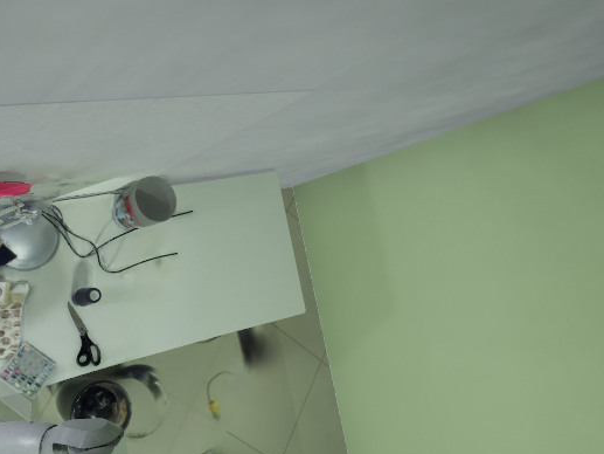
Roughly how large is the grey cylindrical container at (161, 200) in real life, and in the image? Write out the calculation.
Real size ≈ 19.9 cm
Edges: (114, 212), (173, 193)
Size in the image = √((173 - 114)² + (212 - 193)²) = 62 px
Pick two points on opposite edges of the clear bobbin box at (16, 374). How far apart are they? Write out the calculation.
Real size ≈ 12.1 cm
Edges: (4, 366), (39, 391)
Size in the image = √((39 - 4)² + (391 - 366)²) = 43 px
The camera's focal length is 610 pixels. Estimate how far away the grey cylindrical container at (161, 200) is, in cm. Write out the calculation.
Distance = focal length · real size / size in the image = 610 · 19.9 / 62 = 195.8 cm
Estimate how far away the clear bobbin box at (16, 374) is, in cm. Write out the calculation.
Distance = focal length · real size / size in the image = 610 · 12.1 / 43 = 171.7 cm
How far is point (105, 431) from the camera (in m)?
1.258
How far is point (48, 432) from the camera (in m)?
1.309
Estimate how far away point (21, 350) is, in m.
1.726
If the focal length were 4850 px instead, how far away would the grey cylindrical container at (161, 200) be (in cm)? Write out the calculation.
Distance = focal length · real size / size in the image = 4850 · 19.9 / 62 = 1556.7 cm
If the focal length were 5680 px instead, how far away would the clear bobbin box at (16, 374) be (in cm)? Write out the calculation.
Distance = focal length · real size / size in the image = 5680 · 12.1 / 43 = 1598.3 cm
